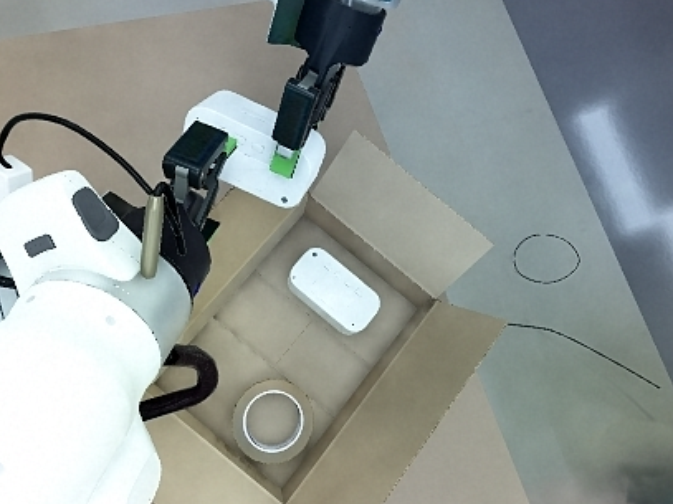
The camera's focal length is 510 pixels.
> What's the distance to the spot at pixel (100, 218) from the camera position?
0.293 meters
> What's the range from the camera to the spot at pixel (20, 204)?
0.284 meters
> So how far is the spot at pixel (100, 218) from the spot at pixel (80, 498)?
0.147 meters
> what is distance of the spot at pixel (119, 99) to the camera
0.828 meters
> Can you see whether the spot at pixel (348, 116) or the spot at pixel (80, 498) is farther from the camera?
the spot at pixel (348, 116)
> Tell me the distance from the viewpoint to the spot at pixel (105, 81).
0.832 meters
> Camera-to-spot at pixel (262, 339) range?
0.767 meters
